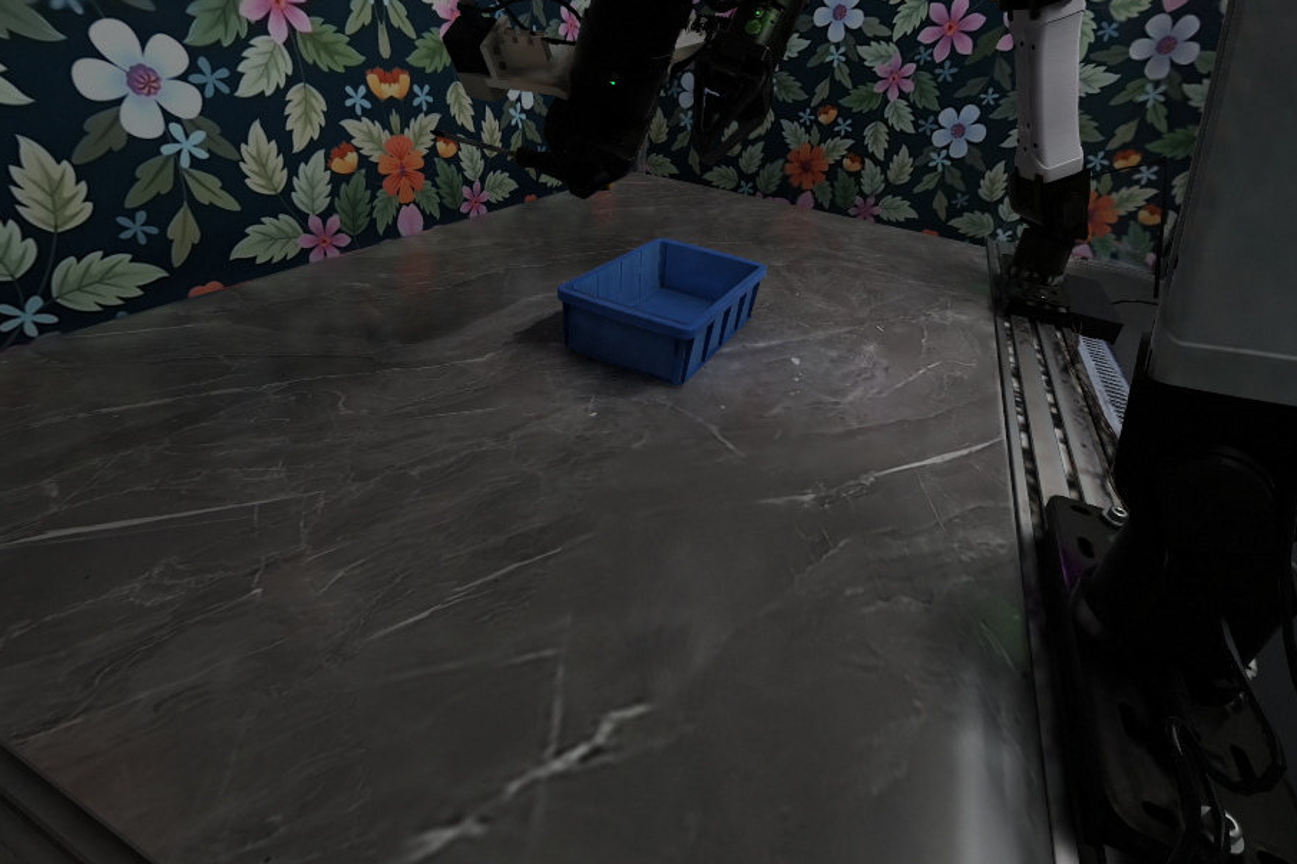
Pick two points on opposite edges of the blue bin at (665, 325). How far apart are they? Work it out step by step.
Physical size ≈ 17.3 cm
Opposite edges: (576, 277), (737, 330)
Apparent size = √((737 - 576)² + (330 - 277)²) = 169 px
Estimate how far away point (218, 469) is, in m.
0.353
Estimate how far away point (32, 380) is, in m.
0.406
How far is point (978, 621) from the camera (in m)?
0.323
